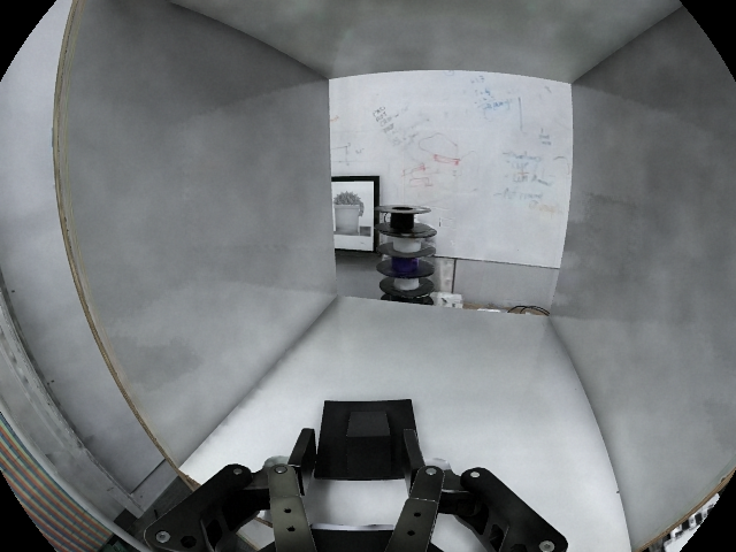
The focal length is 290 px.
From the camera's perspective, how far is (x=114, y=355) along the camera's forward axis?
0.10 metres

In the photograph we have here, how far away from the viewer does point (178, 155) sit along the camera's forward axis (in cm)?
13.0

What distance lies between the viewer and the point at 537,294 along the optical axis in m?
1.08

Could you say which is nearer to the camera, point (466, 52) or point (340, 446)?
point (340, 446)

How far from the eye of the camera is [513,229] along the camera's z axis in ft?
3.36

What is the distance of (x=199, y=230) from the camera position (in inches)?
6.15

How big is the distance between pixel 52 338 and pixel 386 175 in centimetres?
148.1

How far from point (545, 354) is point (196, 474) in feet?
1.04

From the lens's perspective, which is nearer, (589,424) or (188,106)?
(188,106)

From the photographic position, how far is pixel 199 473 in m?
0.13

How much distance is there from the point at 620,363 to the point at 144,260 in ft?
1.01

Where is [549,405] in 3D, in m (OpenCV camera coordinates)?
(0.145, 0.104, 0.182)

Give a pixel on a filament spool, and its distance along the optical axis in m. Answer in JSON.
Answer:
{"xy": [399, 245], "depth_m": 0.940}

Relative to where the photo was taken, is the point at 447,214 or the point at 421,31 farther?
the point at 447,214

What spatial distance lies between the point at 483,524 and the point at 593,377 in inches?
6.68

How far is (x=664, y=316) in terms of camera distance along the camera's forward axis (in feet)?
0.33

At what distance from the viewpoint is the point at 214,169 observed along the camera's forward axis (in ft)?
0.53

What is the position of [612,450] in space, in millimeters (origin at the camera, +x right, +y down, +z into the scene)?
(169, 121, 120)
